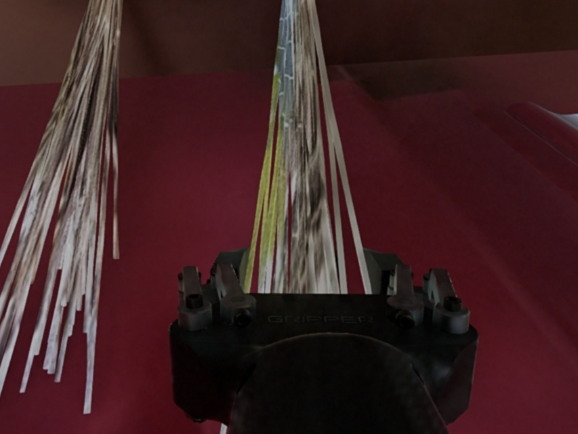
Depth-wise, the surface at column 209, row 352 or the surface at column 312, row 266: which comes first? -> The surface at column 209, row 352.
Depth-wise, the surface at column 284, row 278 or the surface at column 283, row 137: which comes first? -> The surface at column 284, row 278.
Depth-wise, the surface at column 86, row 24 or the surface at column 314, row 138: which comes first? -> The surface at column 314, row 138.
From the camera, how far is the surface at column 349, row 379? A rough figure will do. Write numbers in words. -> Seven centimetres.
